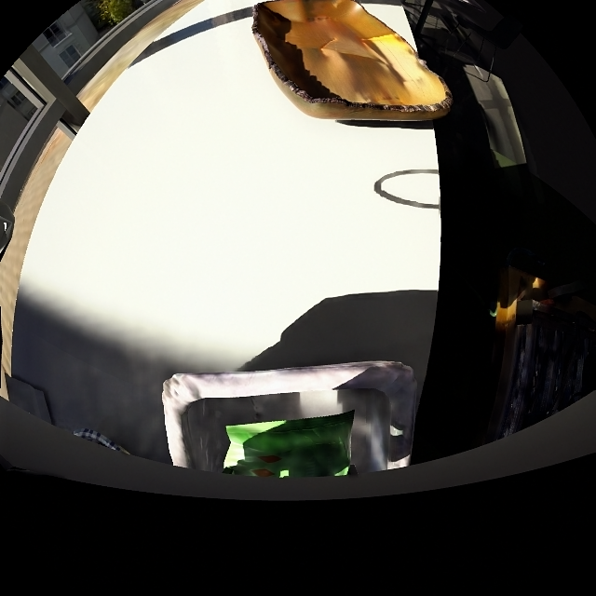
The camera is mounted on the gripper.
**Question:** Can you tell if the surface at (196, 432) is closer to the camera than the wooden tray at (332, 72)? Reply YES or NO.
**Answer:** YES.

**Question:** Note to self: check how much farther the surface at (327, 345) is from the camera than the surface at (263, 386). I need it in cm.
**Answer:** 9.1

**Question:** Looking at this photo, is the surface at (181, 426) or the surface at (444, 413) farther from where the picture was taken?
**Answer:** surface at (444, 413)

